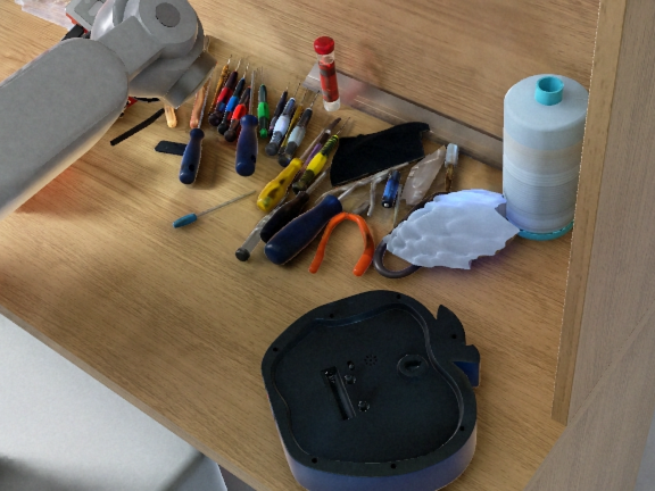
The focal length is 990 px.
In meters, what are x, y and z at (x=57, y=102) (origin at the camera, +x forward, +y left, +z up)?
(0.745, 0.203, 0.107)

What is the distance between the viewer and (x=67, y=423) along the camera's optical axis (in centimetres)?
151.5

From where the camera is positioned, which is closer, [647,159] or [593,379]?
[647,159]

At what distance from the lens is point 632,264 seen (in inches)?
31.75

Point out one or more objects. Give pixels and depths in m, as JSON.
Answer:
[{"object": "long navy handled screwdriver", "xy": [198, 133], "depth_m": 1.147}, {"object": "long translucent strip", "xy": [386, 103], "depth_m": 1.151}]

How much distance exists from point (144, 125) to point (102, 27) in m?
0.088

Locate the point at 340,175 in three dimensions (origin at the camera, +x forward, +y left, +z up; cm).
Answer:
(109.5, -1.5, 7.8)

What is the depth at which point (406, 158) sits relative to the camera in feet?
3.609

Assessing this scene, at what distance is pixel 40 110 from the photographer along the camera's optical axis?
2.412 ft

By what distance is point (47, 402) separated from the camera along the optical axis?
154.4cm

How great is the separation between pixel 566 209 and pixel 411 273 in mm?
168

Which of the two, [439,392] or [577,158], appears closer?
[439,392]

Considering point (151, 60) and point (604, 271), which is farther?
point (151, 60)

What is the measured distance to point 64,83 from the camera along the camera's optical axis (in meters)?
0.753

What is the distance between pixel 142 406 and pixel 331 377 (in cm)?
18.8

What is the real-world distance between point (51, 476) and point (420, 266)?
751mm

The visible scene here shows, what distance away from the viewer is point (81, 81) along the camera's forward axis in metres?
0.761

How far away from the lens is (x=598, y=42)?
567 mm
